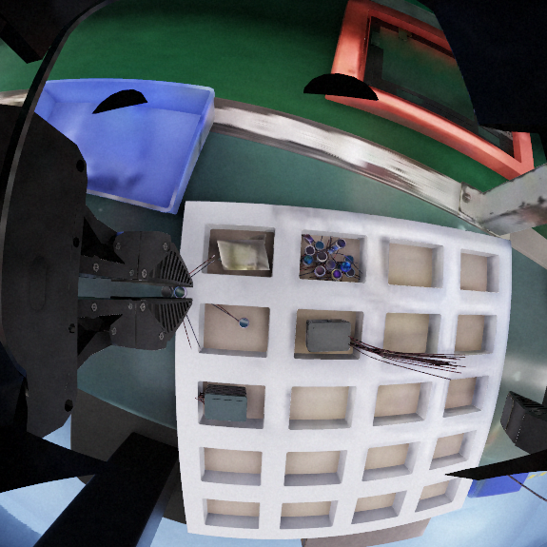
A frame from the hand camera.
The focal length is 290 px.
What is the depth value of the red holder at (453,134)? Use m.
0.261 m
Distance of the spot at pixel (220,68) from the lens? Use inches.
11.0 in
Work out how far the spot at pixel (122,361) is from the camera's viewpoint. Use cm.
25.2 cm
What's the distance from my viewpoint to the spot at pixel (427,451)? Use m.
0.235 m
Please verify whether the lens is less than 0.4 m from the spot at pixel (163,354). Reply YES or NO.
YES
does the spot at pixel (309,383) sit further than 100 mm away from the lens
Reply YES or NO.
YES
